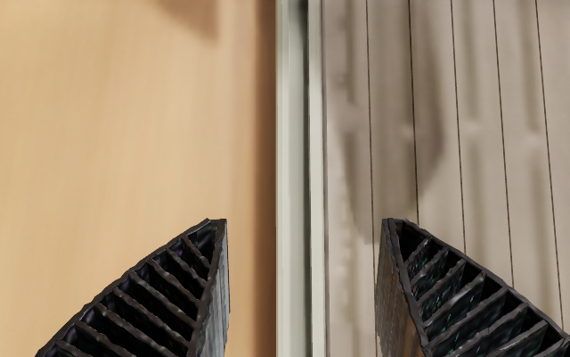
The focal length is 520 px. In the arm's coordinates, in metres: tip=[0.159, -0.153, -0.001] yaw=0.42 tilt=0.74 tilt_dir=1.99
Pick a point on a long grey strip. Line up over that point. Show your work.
Long grey strip: at (300, 291)
Going straight down, the gripper lands at: (299, 264)
Offset right in the picture ~ 0.000 m
Offset up in the picture ~ -0.007 m
Picture right, in the arm's axes = (cos(yaw), sin(yaw)) = (cos(0.42), sin(0.42)) = (0.913, 0.408)
Picture up, in the arm's axes = (-sin(yaw), cos(yaw)) = (-0.408, 0.913)
Move = offset right * picture right + offset up * picture up = 0.000 * (0.913, 0.408) + (-0.007) * (-0.408, 0.913) = (0.003, -0.006) m
Goal = tip + move = (0.159, -0.153) + (0.003, -0.006) = (0.162, -0.159) m
Distance to move = sqrt(0.003**2 + (-0.006)**2) = 0.007 m
Lined up before moving (within 0.02 m)? 0.007 < 0.02, so yes
